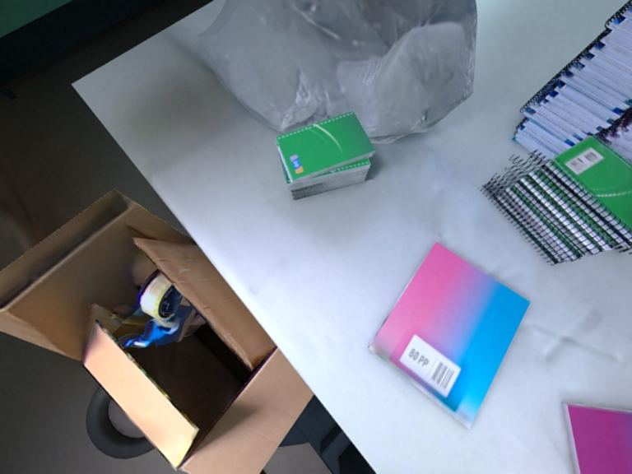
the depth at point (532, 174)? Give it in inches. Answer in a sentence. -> I'd estimate 11.9 in.
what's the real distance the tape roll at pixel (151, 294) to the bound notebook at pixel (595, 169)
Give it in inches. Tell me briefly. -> About 25.7 in apart.
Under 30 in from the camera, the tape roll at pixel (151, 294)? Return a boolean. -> True
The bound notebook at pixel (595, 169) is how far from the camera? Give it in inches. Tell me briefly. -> 10.8 in or so.
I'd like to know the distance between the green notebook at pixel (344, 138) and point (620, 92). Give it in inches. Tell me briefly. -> Approximately 14.0 in.
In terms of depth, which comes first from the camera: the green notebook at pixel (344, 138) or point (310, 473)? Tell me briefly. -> Going with the green notebook at pixel (344, 138).
